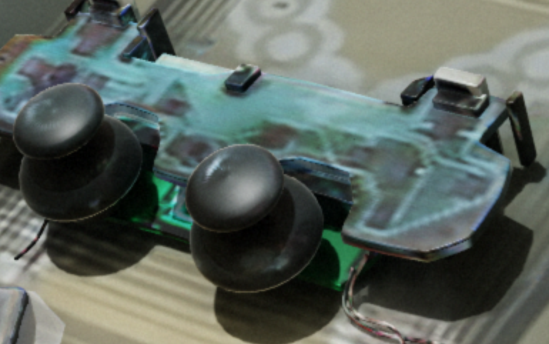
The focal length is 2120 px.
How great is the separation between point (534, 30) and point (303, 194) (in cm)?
8.0

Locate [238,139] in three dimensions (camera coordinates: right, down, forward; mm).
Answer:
(-7, -7, 433)

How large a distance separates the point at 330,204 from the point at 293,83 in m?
0.032

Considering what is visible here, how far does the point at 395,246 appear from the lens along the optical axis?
15.84 inches

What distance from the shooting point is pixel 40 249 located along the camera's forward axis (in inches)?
17.75

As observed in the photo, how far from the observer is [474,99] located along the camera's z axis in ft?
1.380

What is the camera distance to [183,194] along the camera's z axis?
0.445m

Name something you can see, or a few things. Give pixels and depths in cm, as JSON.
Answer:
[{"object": "teal circuit board", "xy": [110, 140], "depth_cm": 43.4}]

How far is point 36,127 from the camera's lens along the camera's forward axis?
42.8 centimetres

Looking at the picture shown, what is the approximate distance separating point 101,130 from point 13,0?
0.092 meters

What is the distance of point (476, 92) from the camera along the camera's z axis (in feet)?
1.377

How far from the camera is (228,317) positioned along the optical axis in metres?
0.423

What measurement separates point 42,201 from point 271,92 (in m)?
0.053

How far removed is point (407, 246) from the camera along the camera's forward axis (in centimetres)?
40.1

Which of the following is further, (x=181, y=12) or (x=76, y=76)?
(x=181, y=12)

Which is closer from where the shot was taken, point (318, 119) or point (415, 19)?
point (318, 119)

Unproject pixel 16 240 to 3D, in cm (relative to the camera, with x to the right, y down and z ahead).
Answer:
(-5.5, 1.5, 45.4)

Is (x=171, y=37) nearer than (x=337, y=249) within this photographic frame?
No
